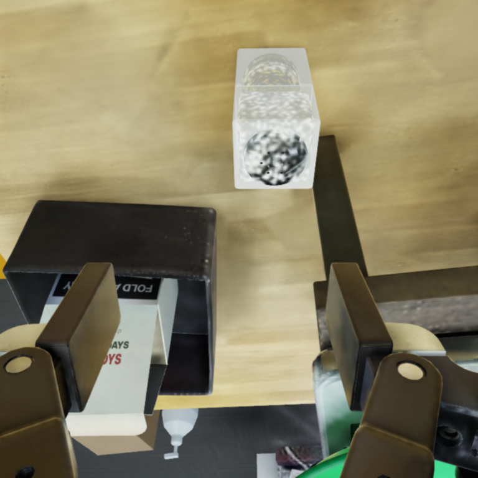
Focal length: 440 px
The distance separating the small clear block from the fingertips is 0.106 metres.
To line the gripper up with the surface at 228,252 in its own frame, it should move 0.004 metres left and 0.094 metres down.
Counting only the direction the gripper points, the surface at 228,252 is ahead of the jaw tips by 0.201 metres.
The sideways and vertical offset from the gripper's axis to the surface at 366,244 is 0.106 metres right and 0.083 metres down.
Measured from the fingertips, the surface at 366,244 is 0.237 metres away.
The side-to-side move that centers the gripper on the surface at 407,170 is 0.119 metres right.
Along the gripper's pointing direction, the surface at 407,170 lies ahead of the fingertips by 0.171 metres.
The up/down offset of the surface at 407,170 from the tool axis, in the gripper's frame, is 0.016 metres down.
